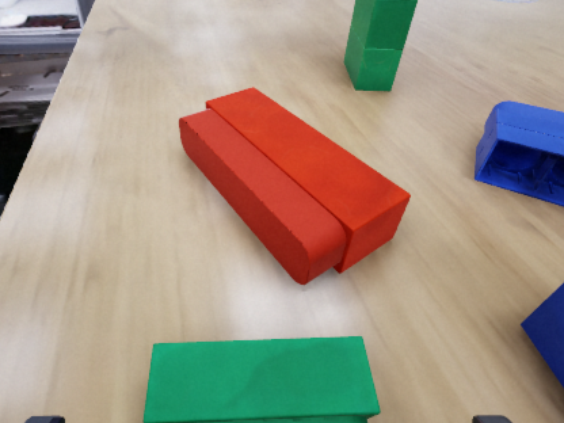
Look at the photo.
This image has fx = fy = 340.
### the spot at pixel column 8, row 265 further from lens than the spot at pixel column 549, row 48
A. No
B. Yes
A

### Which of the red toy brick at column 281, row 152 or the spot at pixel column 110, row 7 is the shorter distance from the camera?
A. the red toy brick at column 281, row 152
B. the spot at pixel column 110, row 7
A

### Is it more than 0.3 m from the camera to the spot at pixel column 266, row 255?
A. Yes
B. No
B

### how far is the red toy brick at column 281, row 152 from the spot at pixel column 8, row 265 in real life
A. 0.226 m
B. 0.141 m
B

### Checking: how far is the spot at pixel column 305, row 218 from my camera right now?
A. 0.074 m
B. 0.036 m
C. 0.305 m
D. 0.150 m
D

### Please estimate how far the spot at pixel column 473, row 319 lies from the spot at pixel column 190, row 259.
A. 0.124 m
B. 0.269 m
A

